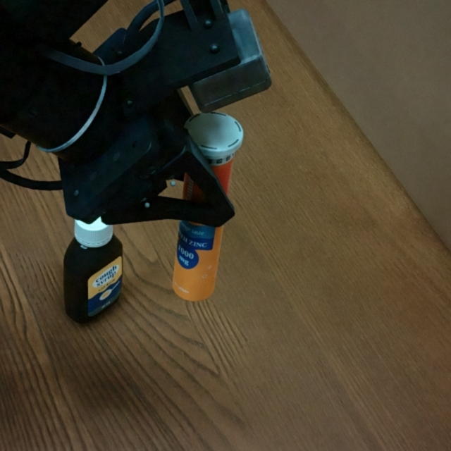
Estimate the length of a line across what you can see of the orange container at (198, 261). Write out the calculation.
Actual size ~ 2.7 cm
Opposite edges: (175, 259), (217, 263)
Apparent size = sqrt((217 - 175)**2 + (263 - 259)**2) = 42 px
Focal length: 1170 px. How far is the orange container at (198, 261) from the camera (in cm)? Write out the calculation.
Distance = focal length * actual size / apparent size = 1170 * 2.7 / 42 = 75.2 cm
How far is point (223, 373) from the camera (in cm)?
95.1
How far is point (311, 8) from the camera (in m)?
1.202
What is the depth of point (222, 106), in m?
0.611
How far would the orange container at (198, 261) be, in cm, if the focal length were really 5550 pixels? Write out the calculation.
Distance = focal length * actual size / apparent size = 5550 * 2.7 / 42 = 356.8 cm
